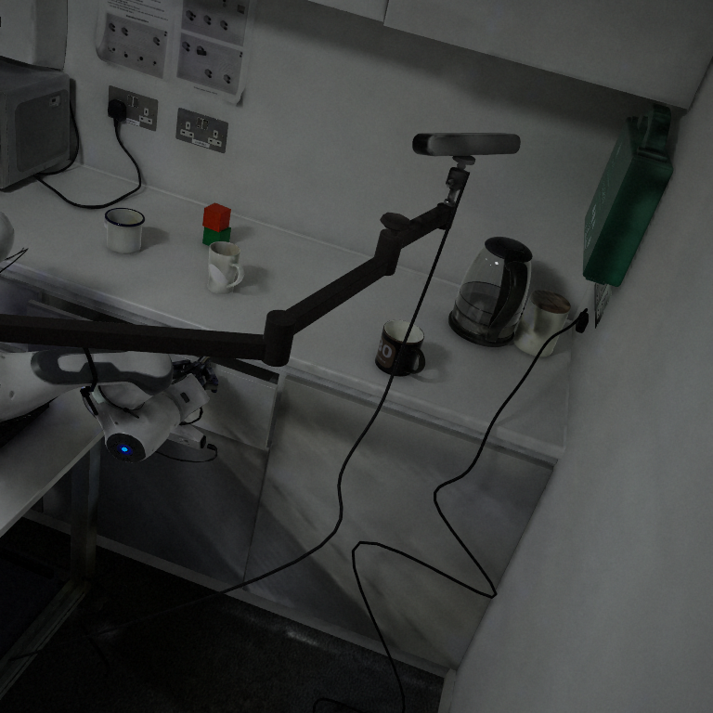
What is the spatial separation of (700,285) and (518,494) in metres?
0.744

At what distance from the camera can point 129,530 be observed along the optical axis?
2.029m

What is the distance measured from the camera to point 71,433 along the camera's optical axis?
4.854 ft

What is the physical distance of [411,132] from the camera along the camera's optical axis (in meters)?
1.878

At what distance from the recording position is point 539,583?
1.355 meters

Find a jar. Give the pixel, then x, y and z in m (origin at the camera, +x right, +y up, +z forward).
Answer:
[534, 332], at (0.424, 0.056, 1.789)

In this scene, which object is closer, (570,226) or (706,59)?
(706,59)

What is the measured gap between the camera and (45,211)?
190.0cm

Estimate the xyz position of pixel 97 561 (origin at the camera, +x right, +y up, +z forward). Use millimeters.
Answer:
(-737, -584, 2141)

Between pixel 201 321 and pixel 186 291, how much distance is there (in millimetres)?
126

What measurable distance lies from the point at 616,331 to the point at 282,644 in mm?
1252

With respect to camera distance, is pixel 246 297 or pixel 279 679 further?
pixel 279 679

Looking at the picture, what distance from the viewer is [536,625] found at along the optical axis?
1278 millimetres

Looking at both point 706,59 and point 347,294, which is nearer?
point 347,294

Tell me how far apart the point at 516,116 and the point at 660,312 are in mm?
817

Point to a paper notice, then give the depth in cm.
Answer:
[210,61], 192.4 cm

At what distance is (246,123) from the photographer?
6.497 ft

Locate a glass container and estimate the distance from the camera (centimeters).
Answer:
(486, 304), 175.3 centimeters

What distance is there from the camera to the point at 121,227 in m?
1.761

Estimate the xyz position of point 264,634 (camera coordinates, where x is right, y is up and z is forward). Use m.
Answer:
(-0.253, -0.763, 2.060)
